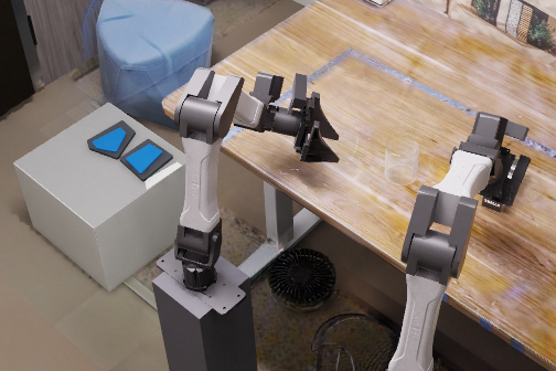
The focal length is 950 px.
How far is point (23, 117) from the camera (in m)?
3.65
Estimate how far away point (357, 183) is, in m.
2.09
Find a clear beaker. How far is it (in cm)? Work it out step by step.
Pixel: (401, 151)
Edge pixels: (402, 132), (402, 185)
Size in the image = 185 - 132 = 53 px
Real size ≈ 11.4 cm
Depth = focal length · real size / size in the image = 950 · 11.4 / 53 = 204.3 cm
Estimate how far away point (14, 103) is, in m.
3.63
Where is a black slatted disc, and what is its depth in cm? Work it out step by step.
Pixel: (296, 293)
Edge pixels: (279, 303), (326, 256)
Size in the image = √((326 - 279)² + (303 - 256)²) = 66 px
Real size ≈ 21.4 cm
Depth = focal length · real size / size in the image = 950 · 21.4 / 66 = 308.0 cm
